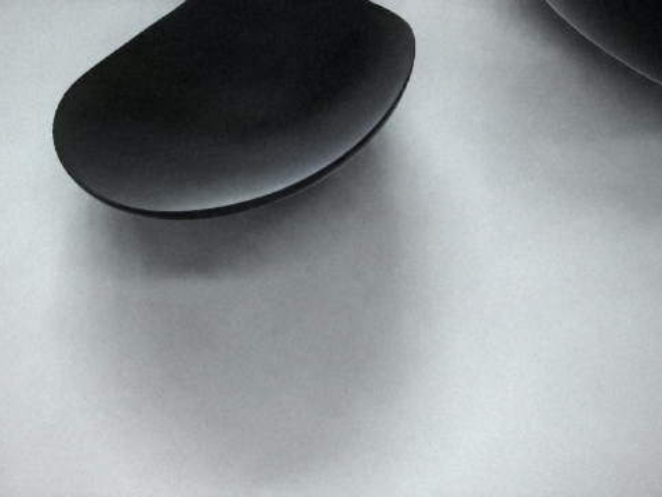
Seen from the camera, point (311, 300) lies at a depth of 185 mm.
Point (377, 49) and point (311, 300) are 61 mm apart.
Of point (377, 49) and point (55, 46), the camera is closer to point (377, 49).
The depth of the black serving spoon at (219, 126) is 220 mm.
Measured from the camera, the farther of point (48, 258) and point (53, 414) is point (48, 258).
